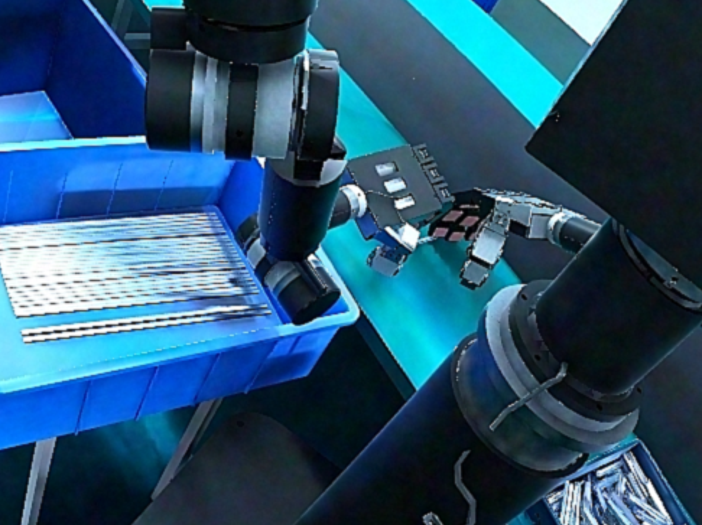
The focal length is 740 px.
[request] Need the closer of the surface at column 123, row 348 and the blue crate near column 77, row 369 to the camera.
[reply] The blue crate near column 77, row 369
[request] Depth estimate for the surface at column 265, row 23, please.
[reply] About 52.3cm
[request] What's the distance from my viewpoint to the surface at column 136, row 155?
[reply] About 111.1cm
